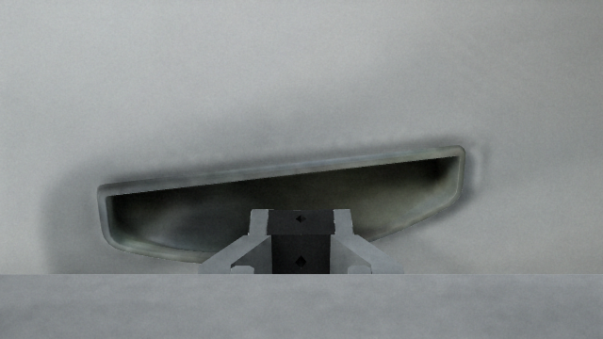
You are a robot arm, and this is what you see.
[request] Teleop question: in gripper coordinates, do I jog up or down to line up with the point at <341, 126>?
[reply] up
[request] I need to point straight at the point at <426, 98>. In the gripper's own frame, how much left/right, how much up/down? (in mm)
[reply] 37 right, 36 up
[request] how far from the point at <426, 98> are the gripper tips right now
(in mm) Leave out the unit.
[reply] 54
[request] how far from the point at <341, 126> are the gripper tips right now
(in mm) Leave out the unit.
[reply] 33
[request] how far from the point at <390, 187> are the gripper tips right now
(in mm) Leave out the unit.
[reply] 36
